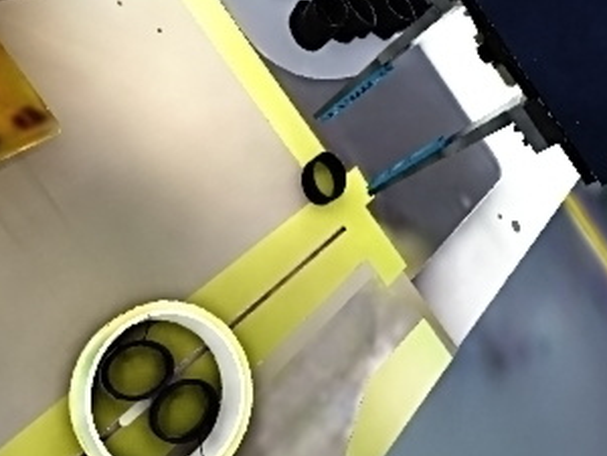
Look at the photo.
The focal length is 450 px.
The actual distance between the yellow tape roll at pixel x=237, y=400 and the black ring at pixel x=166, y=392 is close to 36 mm.
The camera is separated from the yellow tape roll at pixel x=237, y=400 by 222 mm.
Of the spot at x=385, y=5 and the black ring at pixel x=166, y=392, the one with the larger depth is the spot at x=385, y=5.
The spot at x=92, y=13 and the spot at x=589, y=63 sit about 261 mm from each other.
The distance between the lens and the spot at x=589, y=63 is 222 mm.
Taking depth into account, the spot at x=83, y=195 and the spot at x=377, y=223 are 206 mm apart.
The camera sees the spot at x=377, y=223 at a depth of 345 mm.
